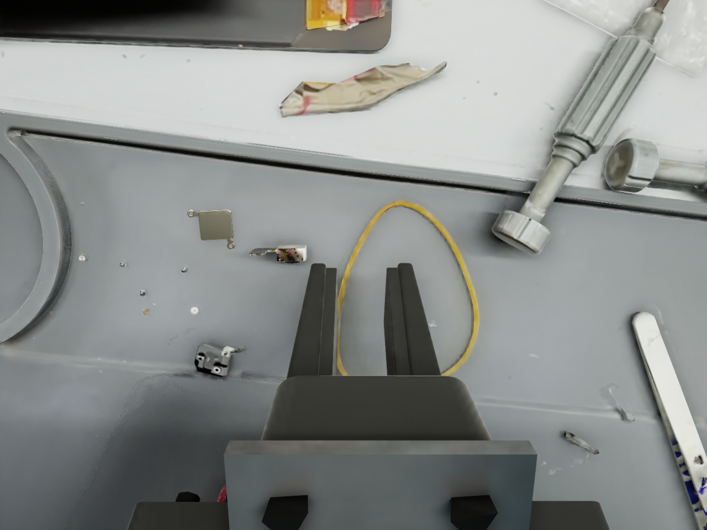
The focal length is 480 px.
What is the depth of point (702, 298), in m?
0.184
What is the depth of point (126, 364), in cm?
17.7
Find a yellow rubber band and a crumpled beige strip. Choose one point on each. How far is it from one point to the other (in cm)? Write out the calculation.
Yellow rubber band: pixel (420, 209), depth ~ 17.0 cm
Crumpled beige strip: pixel (315, 102), depth ~ 16.4 cm
Offset across the image ~ 5.1 cm
Depth offset = 17.0 - 16.4 = 0.6 cm
Distance = sqrt(offset across the image**2 + depth offset**2) = sqrt(5.1**2 + 0.6**2) = 5.1 cm
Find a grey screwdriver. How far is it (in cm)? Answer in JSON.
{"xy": [636, 163], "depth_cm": 15.8}
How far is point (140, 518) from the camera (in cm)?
7.4
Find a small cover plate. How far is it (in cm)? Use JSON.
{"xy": [219, 229], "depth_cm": 16.9}
